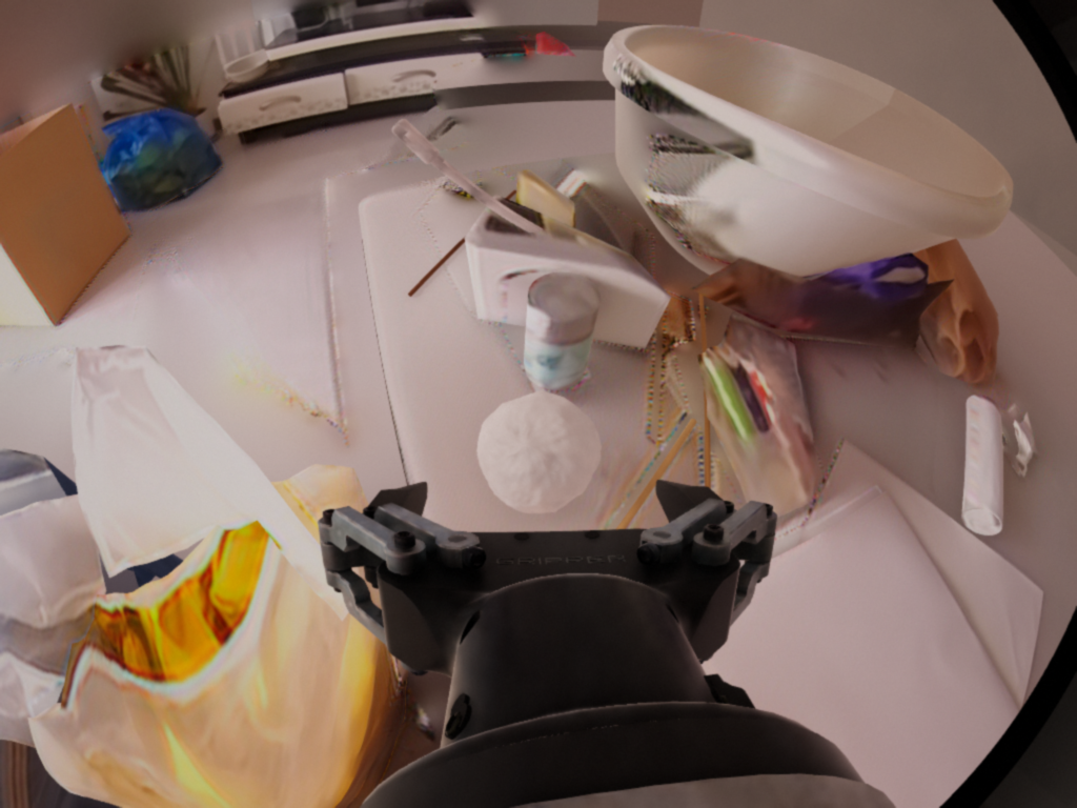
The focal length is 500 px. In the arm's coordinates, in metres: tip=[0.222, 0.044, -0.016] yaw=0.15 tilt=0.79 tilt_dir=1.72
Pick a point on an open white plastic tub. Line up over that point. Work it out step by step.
Open white plastic tub: at (746, 175)
Where the gripper would land: (537, 534)
Error right in the image ~ 0.125 m
Error up in the image ~ 0.150 m
Image right, in the arm's axes = (cos(yaw), sin(yaw)) = (cos(0.15), sin(0.15)) = (0.989, 0.149)
Image up, in the arm's axes = (-sin(yaw), cos(yaw)) = (-0.149, 0.989)
Move = error right * image right + error up * image up = 0.125 * (0.989, 0.149) + 0.150 * (-0.149, 0.989) = (0.101, 0.167) m
Target = tip + move = (0.222, 0.044) + (0.101, 0.167) = (0.323, 0.211) m
Length of the move = sqrt(0.101**2 + 0.167**2) = 0.195 m
Lined up before the move (within 0.02 m)? 0.195 >= 0.02, so no
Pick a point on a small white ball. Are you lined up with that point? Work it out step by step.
Small white ball: at (515, 441)
Where the gripper would land: (537, 534)
Error right in the image ~ -0.011 m
Error up in the image ~ 0.026 m
Image right, in the arm's axes = (cos(yaw), sin(yaw)) = (cos(0.15), sin(0.15)) = (0.989, 0.149)
Image up, in the arm's axes = (-sin(yaw), cos(yaw)) = (-0.149, 0.989)
Move = error right * image right + error up * image up = -0.011 * (0.989, 0.149) + 0.026 * (-0.149, 0.989) = (-0.015, 0.024) m
Target = tip + move = (0.222, 0.044) + (-0.015, 0.024) = (0.207, 0.068) m
Length of the move = sqrt((-0.015)**2 + 0.024**2) = 0.028 m
Lined up (within 0.02 m)? 0.028 >= 0.02, so no
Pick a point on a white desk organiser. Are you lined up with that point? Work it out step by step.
White desk organiser: at (504, 245)
Where the gripper would land: (537, 534)
Error right in the image ~ -0.019 m
Error up in the image ~ 0.175 m
Image right, in the arm's axes = (cos(yaw), sin(yaw)) = (cos(0.15), sin(0.15)) = (0.989, 0.149)
Image up, in the arm's axes = (-sin(yaw), cos(yaw)) = (-0.149, 0.989)
Move = error right * image right + error up * image up = -0.019 * (0.989, 0.149) + 0.175 * (-0.149, 0.989) = (-0.045, 0.170) m
Target = tip + move = (0.222, 0.044) + (-0.045, 0.170) = (0.177, 0.214) m
Length of the move = sqrt((-0.045)**2 + 0.170**2) = 0.176 m
Lined up (within 0.02 m)? 0.176 >= 0.02, so no
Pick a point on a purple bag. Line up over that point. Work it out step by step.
Purple bag: at (798, 305)
Where the gripper would land: (537, 534)
Error right in the image ~ 0.215 m
Error up in the image ~ 0.164 m
Image right, in the arm's axes = (cos(yaw), sin(yaw)) = (cos(0.15), sin(0.15)) = (0.989, 0.149)
Image up, in the arm's axes = (-sin(yaw), cos(yaw)) = (-0.149, 0.989)
Move = error right * image right + error up * image up = 0.215 * (0.989, 0.149) + 0.164 * (-0.149, 0.989) = (0.188, 0.194) m
Target = tip + move = (0.222, 0.044) + (0.188, 0.194) = (0.410, 0.238) m
Length of the move = sqrt(0.188**2 + 0.194**2) = 0.270 m
Lined up before the move (within 0.02 m)? 0.270 >= 0.02, so no
